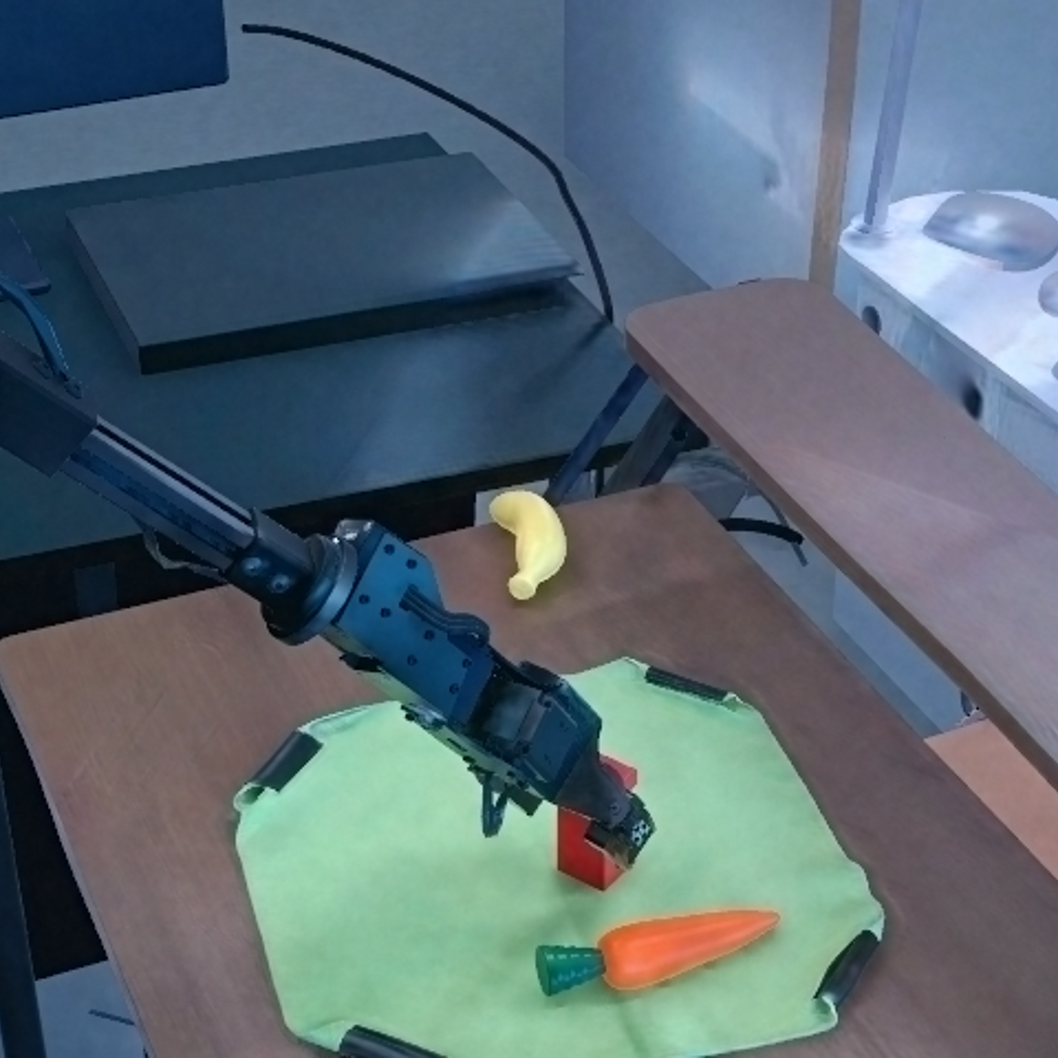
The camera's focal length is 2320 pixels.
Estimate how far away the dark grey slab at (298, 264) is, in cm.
189.3
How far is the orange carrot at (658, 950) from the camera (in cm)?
106.5
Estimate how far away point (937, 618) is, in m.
1.120
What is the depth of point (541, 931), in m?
1.116
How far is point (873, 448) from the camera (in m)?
1.256
